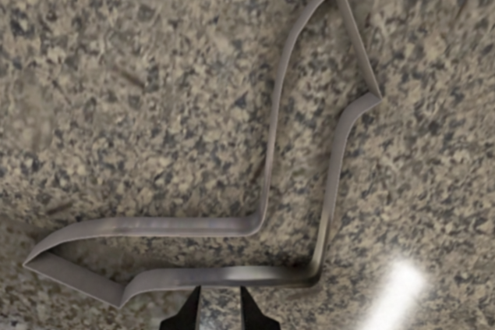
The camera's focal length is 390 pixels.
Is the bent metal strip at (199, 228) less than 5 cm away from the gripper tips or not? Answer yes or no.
no

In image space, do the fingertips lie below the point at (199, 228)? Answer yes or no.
yes

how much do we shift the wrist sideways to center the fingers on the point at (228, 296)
0.5 cm right

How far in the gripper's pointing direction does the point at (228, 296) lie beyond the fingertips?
9.2 cm

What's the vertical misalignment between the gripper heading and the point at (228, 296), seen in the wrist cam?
6.6 cm down

